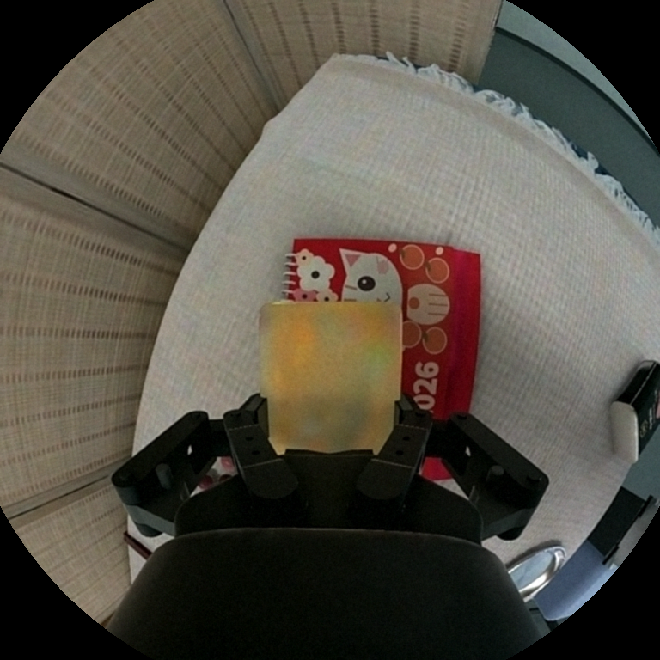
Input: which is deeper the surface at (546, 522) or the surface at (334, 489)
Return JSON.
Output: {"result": "surface at (546, 522)"}
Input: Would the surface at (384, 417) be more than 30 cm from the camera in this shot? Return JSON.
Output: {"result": false}
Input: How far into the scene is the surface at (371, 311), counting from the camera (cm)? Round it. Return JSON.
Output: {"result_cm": 12}
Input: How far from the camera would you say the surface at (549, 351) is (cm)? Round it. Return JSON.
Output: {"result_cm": 19}
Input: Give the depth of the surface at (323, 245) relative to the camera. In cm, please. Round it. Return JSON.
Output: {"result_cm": 21}
